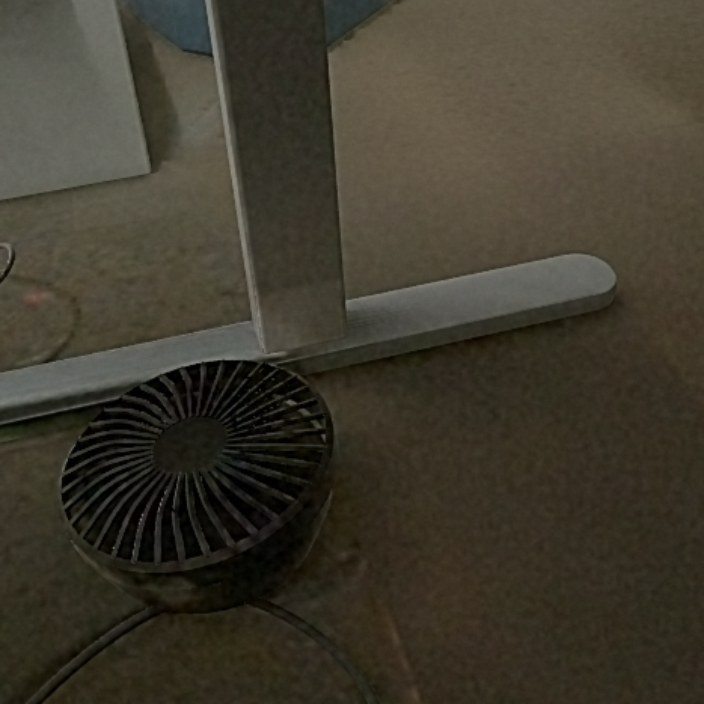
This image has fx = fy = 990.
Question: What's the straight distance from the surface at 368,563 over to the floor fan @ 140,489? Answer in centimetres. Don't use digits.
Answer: Eighteen centimetres.

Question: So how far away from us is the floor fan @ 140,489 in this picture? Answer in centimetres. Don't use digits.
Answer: Seventy centimetres.

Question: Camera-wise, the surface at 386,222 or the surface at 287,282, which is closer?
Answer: The surface at 287,282.

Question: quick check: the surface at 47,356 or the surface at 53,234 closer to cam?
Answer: The surface at 47,356.

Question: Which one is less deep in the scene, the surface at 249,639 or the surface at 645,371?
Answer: The surface at 249,639.

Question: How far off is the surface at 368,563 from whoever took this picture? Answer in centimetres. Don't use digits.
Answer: Seventy-three centimetres.

